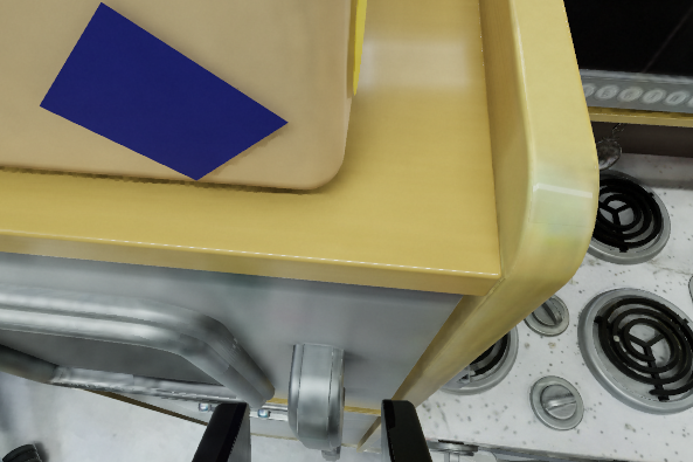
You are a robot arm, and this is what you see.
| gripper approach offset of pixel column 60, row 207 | 0.3 in. |
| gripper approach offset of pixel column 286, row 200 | 0.3 in. |
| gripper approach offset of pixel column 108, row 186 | 0.4 in. |
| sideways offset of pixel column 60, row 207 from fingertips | 2.1 in left. |
